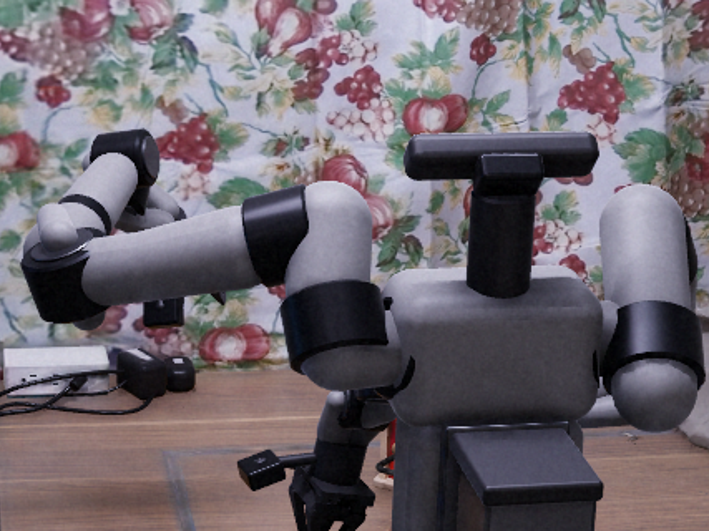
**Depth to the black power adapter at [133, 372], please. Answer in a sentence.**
In this image, the depth of the black power adapter at [133, 372] is roughly 2.99 meters.

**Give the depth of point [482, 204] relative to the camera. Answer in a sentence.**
The scene depth at point [482, 204] is 2.02 meters.

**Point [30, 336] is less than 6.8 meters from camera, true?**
yes

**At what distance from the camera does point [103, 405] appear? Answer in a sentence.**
Point [103, 405] has a depth from the camera of 2.98 meters.

